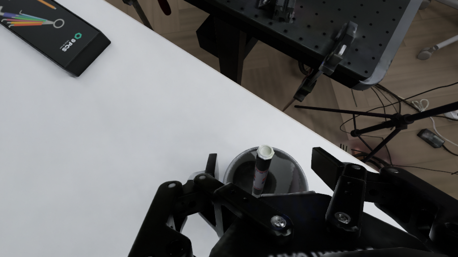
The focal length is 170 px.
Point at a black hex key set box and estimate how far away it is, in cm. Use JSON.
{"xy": [81, 50], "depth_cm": 31.8}
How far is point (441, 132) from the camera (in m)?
1.024
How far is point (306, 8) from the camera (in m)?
0.314
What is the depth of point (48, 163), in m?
0.305
